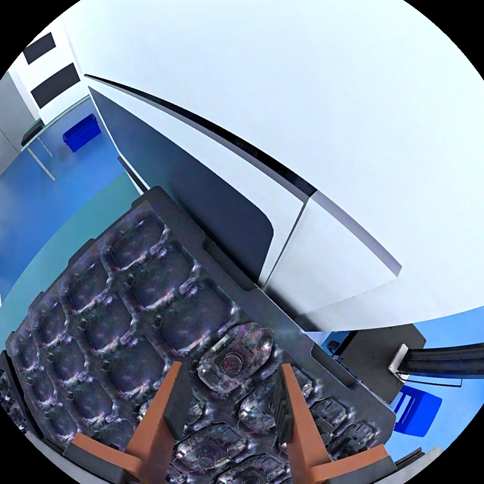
**Question:** so is the spot at pixel column 326, row 356 left of the tool tip or what
**Answer:** no

**Question:** so is the spot at pixel column 43, row 316 left of the tool tip or what
**Answer:** yes

**Question:** so is the spot at pixel column 168, row 289 left of the tool tip or what
**Answer:** yes

**Question:** Hand frame: the spot at pixel column 168, row 289's up/down offset from the tool axis (cm)? Number only. Positive means down.
**Answer:** -1.9

**Question:** Estimate how far from the lens the spot at pixel column 326, row 356 is. In cm, please. Number only.
**Answer:** 14.9

**Question:** Give the along-axis distance from the fingertip plane to the spot at pixel column 168, row 289. In cm, please. Number only.
**Answer:** 8.9

